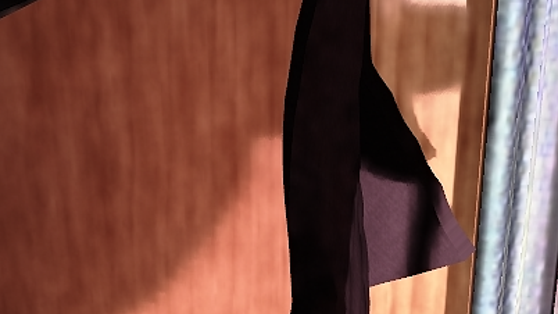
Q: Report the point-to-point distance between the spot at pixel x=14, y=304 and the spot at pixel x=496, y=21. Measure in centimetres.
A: 24.4 cm
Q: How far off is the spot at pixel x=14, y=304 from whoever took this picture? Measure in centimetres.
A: 39.7 cm
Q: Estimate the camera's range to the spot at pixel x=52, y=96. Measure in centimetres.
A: 36.0 cm
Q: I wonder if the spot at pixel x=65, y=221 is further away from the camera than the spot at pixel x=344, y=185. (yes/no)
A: yes
